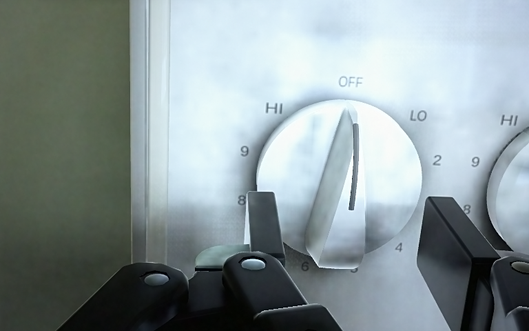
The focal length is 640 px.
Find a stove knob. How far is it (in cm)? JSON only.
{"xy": [343, 209], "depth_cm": 17.2}
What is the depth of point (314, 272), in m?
0.208
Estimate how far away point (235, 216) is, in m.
0.200
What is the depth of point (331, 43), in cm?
18.3
